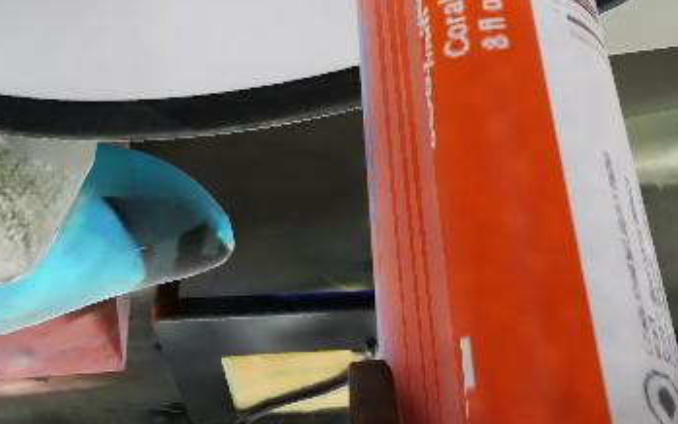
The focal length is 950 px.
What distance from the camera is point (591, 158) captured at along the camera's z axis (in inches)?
6.33

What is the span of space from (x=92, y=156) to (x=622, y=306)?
0.702m

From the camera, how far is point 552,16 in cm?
17.7

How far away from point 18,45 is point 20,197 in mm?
108

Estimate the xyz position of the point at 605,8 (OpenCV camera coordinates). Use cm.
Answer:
(15.3, -11.7, 55.0)

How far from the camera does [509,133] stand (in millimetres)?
161

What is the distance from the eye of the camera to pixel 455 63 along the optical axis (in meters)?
0.171

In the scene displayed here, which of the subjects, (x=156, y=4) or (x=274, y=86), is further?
(x=156, y=4)

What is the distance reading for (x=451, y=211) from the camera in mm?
156

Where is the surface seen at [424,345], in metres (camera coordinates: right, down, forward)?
(0.013, 0.021, 0.149)

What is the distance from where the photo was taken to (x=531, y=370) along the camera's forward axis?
137 mm

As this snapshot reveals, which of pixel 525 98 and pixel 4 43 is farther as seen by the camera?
pixel 4 43

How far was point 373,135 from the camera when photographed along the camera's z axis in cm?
18.2

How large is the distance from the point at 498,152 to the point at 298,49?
439mm

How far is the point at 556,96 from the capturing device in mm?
166

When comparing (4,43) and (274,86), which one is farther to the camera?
(4,43)

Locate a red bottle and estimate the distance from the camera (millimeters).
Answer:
(459, 67), 171 millimeters

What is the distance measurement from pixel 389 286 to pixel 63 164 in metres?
0.627
